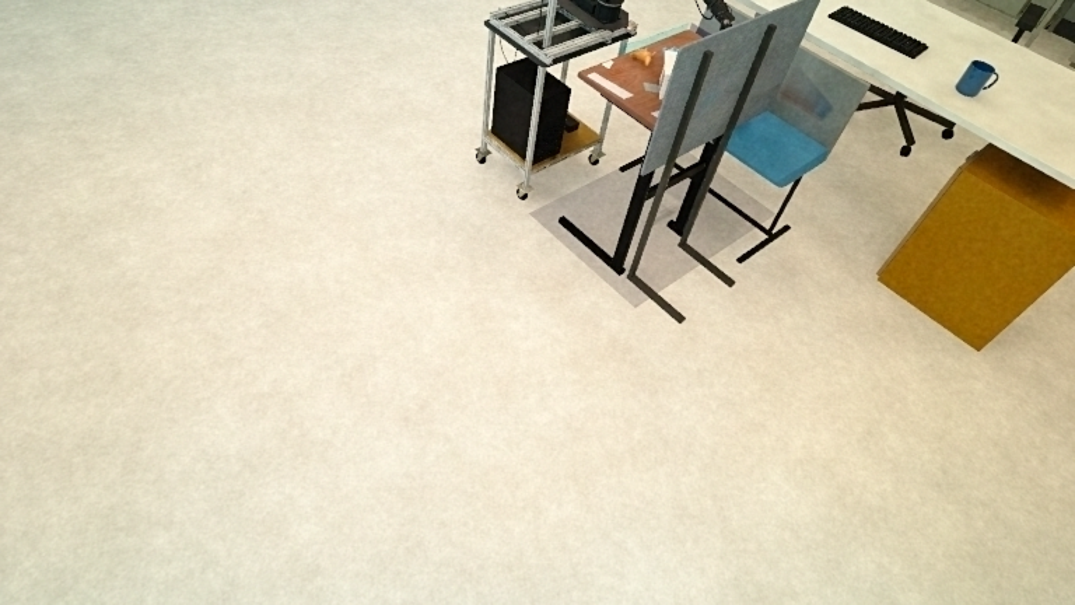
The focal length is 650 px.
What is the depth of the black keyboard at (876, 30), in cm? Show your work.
Physical size ≈ 36.4 cm
Edge pixels: (835, 9), (922, 53)
Size in pixels = √((922 − 835)² + (53 − 9)²) = 97 px
Depth = focal length × physical size / size in pixels = 650 × 36.4 / 97 = 243.9 cm
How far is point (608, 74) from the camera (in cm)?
215.8
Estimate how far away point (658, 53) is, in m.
2.288
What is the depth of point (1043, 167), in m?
2.032
